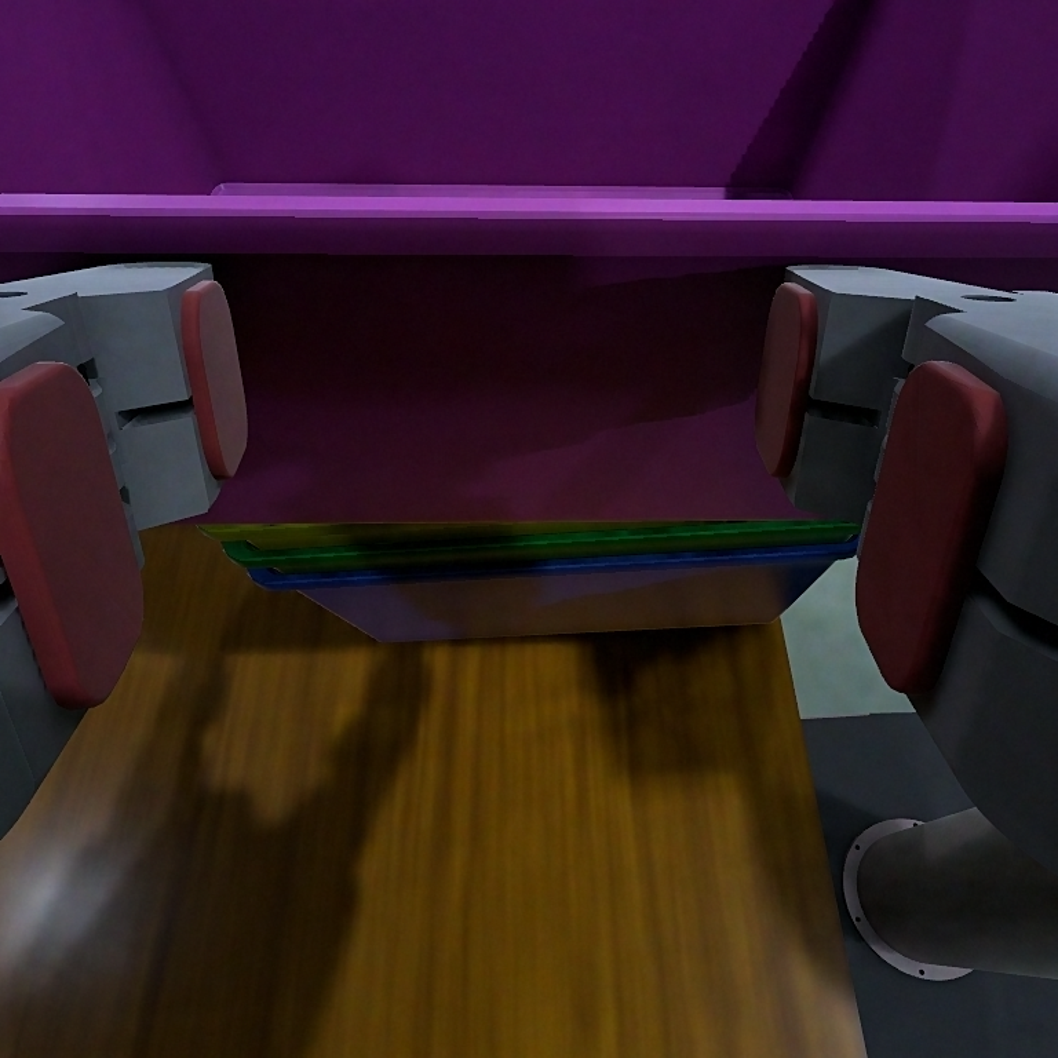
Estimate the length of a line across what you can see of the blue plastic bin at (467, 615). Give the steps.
True size: about 28.6 cm
Edges: (322, 606), (818, 578)
Size in pixels = sqrt((818 - 322)^2 + (606 - 578)^2) = 497 px
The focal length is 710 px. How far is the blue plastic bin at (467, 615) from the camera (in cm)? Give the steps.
Depth = focal length * true size / size in pixels = 710 * 28.6 / 497 = 40.9 cm
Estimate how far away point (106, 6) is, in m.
0.267
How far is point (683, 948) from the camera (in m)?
0.398
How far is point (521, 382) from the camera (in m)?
0.177
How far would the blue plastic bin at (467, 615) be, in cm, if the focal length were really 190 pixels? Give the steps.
Depth = focal length * true size / size in pixels = 190 * 28.6 / 497 = 10.9 cm
